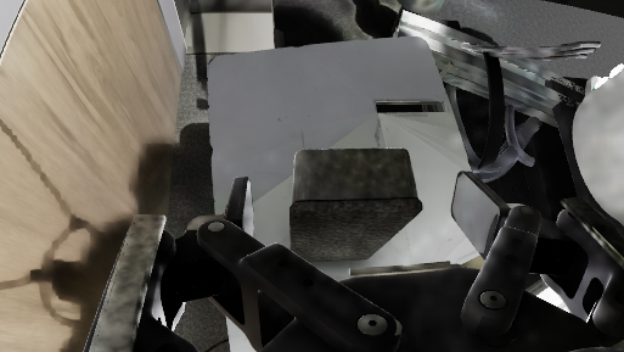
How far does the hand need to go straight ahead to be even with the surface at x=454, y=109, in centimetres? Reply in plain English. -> Along where the gripper points, the separation between its tips and the surface at x=454, y=109 is 19.5 cm.
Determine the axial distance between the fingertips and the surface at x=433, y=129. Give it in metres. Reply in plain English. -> The fingertips would come level with the surface at x=433, y=129 after a forward move of 0.129 m.
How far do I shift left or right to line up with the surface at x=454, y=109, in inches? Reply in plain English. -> To line the gripper up with the surface at x=454, y=109, it needs to move 5.3 in to the right.
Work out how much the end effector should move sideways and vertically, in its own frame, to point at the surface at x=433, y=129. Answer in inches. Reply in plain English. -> To center the surface at x=433, y=129 on the tool axis, the gripper moves 3.4 in to the right and 0.7 in down.
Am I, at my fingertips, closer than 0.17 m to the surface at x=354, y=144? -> Yes
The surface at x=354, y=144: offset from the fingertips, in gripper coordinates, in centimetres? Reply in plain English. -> The fingertips will meet the surface at x=354, y=144 after a gripper-frame move of 2.1 cm to the right, 2.8 cm down and 12.1 cm forward.
